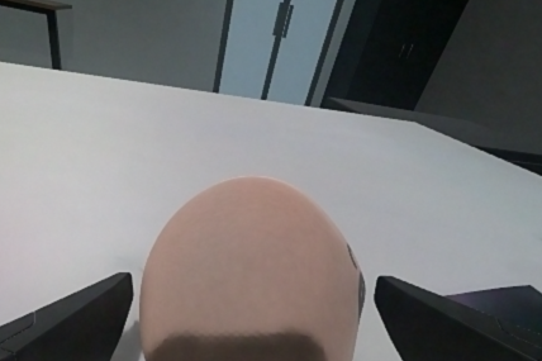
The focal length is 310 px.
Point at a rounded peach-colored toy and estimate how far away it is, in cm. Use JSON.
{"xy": [271, 318], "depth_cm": 7.4}
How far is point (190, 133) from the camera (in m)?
0.38
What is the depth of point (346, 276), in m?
0.09
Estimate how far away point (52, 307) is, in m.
0.08
